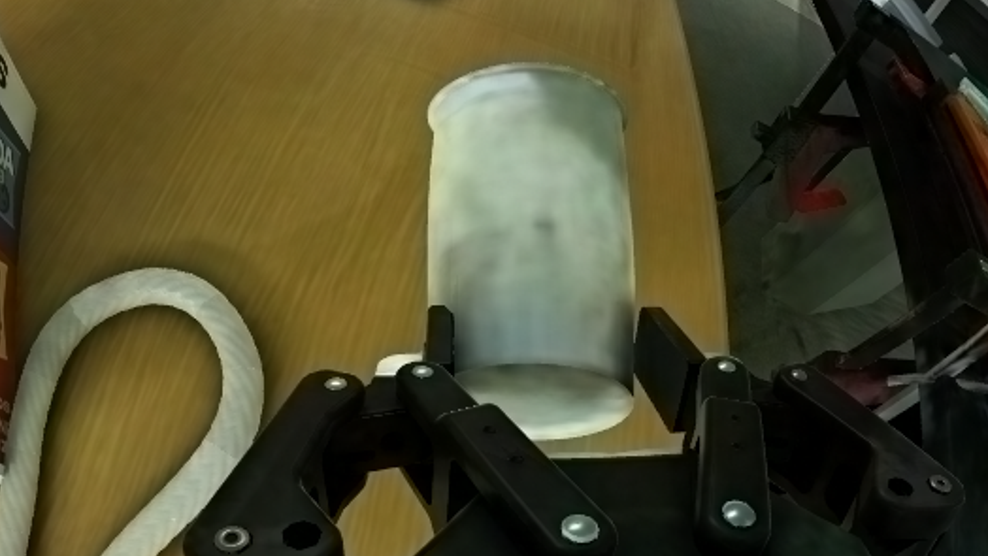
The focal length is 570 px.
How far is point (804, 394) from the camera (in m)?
0.106
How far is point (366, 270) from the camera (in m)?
0.284
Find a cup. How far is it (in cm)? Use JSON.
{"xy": [568, 342], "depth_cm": 13.9}
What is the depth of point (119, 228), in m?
0.276
